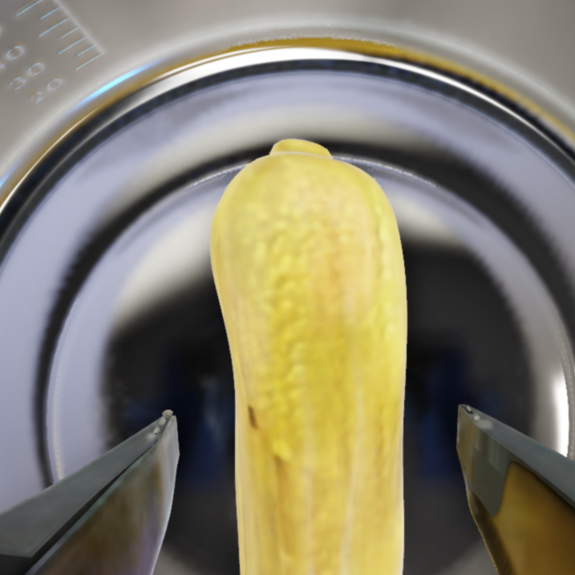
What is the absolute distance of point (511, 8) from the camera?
0.119 m

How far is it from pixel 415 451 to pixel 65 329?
9.3 cm

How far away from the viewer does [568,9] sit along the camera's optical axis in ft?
0.366

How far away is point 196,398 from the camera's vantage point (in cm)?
15.3

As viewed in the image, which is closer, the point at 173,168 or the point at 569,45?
the point at 569,45

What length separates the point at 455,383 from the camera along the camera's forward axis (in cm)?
15.1

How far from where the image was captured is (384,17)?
0.137m

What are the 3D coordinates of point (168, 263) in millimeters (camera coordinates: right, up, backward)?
(-29, 6, -153)

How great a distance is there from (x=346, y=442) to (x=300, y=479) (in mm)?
11

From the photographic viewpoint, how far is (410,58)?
150mm

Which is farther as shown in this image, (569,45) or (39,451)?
(39,451)

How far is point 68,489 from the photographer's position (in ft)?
0.316

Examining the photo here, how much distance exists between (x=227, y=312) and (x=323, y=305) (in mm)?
20

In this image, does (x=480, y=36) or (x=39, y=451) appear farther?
(x=39, y=451)

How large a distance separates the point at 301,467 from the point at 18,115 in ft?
0.313

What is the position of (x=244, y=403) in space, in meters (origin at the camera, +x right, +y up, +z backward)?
(-0.008, -0.023, -0.121)

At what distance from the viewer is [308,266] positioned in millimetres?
112

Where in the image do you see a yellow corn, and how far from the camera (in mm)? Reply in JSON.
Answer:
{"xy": [331, 513], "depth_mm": 117}
